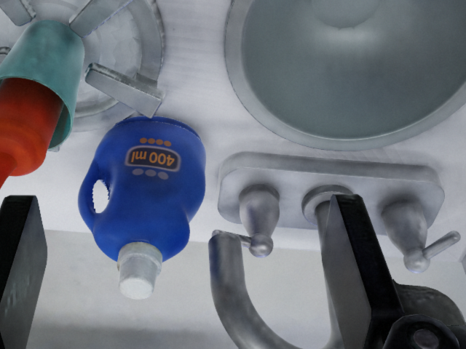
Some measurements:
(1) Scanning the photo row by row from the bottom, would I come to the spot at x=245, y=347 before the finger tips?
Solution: Yes.
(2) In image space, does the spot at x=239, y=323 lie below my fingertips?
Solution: Yes.
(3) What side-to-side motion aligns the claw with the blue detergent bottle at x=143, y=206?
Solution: From here, 2.3 cm left.
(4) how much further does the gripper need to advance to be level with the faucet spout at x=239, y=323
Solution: Around 8.2 cm to go.
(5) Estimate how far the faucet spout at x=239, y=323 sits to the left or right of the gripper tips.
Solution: It's 2.9 cm right.
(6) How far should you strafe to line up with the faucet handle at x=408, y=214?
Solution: For the faucet handle at x=408, y=214: 15.2 cm right.
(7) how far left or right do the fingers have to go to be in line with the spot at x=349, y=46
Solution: My estimate is 11.6 cm right.
